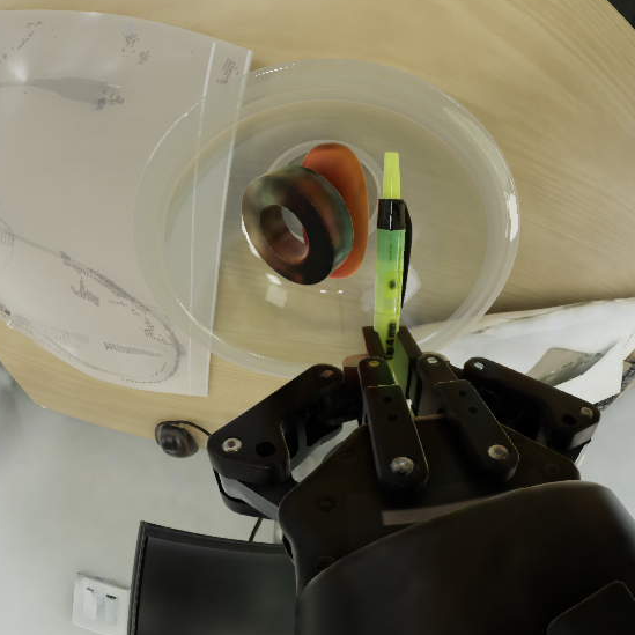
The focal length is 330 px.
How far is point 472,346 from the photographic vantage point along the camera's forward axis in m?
0.250

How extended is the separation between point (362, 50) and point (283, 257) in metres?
0.123

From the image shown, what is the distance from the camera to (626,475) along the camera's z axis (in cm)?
42.4

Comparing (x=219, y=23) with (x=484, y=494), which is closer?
(x=484, y=494)

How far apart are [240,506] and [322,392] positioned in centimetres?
4.7

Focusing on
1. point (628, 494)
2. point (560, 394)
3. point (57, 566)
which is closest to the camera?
point (560, 394)

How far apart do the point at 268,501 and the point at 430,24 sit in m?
0.210

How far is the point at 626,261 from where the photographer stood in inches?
8.66

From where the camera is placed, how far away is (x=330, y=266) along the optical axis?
0.163 meters

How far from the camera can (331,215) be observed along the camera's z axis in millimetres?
148

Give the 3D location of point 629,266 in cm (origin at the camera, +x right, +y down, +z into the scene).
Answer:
(31.5, -4.8, 22.4)

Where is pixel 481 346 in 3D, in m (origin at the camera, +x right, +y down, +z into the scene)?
(0.137, 0.025, 0.253)

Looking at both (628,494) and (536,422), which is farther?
(628,494)

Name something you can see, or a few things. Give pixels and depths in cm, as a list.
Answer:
- black computer mouse (184, 447): 46.9 cm

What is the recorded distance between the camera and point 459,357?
258 millimetres

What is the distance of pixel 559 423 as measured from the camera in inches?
3.16

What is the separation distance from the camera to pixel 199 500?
0.551 meters

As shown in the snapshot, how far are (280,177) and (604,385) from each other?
0.422m
